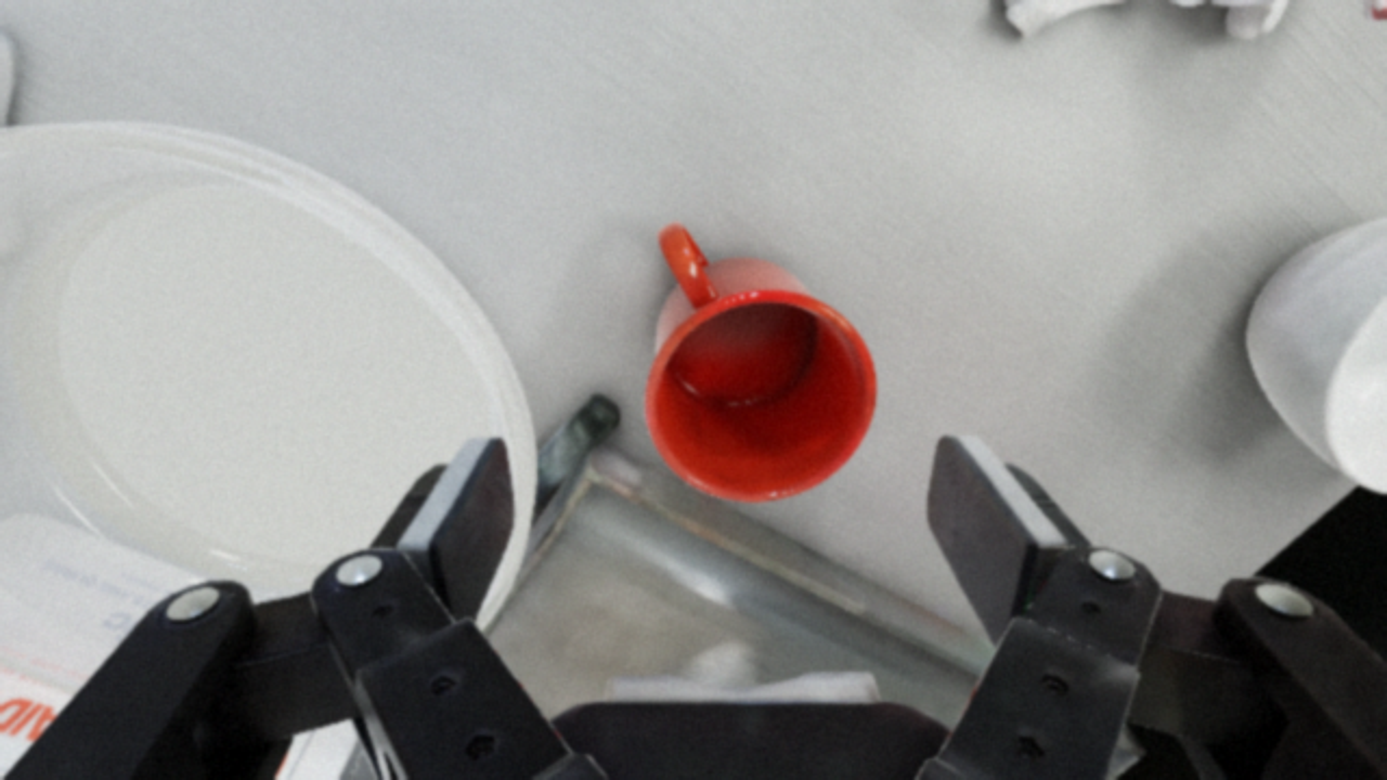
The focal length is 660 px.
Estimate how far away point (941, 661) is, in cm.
42.6
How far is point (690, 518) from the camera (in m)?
0.333
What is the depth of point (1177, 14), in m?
0.283
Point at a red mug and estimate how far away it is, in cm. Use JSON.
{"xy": [792, 360], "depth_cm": 33.7}
